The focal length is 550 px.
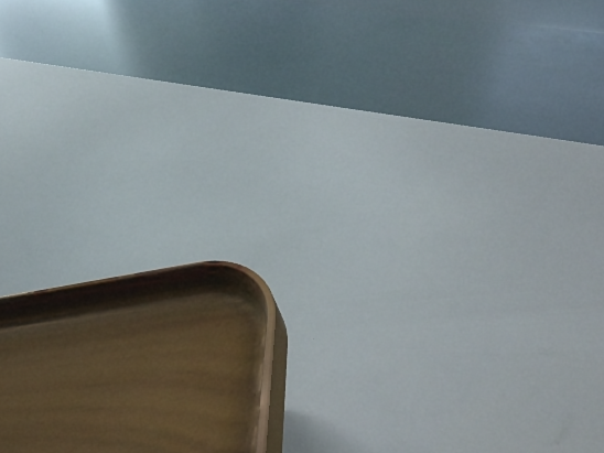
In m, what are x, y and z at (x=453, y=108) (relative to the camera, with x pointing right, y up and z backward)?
(0.507, 0.395, -1.895)

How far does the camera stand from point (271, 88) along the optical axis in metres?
2.05

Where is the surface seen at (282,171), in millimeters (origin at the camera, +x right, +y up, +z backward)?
(-14, 39, -396)

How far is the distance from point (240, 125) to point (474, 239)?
208 mm

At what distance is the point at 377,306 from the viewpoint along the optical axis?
30.0 cm

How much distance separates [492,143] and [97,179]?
0.29 meters

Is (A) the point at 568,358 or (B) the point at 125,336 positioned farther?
(A) the point at 568,358

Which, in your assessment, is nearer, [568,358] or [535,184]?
[568,358]

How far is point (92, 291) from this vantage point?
225 millimetres

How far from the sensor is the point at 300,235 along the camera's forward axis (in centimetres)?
34.5

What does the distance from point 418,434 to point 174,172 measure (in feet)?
0.82

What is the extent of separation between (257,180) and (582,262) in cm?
21.0

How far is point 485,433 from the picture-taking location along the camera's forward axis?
0.24 meters

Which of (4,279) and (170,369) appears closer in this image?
(170,369)

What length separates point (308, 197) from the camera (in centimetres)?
37.2

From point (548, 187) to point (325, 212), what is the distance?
0.485 ft

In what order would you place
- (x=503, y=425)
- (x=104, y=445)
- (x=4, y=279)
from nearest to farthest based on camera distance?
(x=104, y=445)
(x=503, y=425)
(x=4, y=279)

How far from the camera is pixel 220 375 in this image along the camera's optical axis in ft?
0.61

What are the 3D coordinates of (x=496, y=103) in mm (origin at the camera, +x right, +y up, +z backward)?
(654, 415, -1911)

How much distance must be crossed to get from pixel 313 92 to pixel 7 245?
175.9 cm

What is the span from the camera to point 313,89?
2.03 metres

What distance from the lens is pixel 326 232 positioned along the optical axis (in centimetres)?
34.6

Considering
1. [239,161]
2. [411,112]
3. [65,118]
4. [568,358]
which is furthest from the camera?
[411,112]
